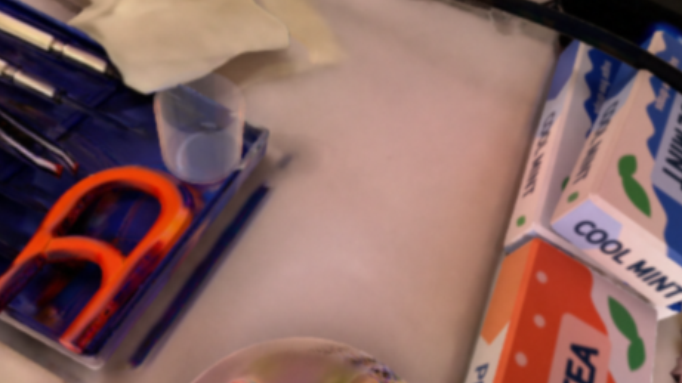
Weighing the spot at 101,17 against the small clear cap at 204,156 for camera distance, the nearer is the small clear cap at 204,156.
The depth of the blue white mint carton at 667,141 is 14 centimeters.
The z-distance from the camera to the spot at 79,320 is 10 centimeters.
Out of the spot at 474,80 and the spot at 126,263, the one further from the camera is the spot at 474,80.
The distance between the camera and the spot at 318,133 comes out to 16 centimeters.
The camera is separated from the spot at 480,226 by 15 centimeters.
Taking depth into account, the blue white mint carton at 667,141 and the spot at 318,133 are 9 centimeters apart.
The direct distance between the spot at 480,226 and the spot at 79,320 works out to 10 centimeters.
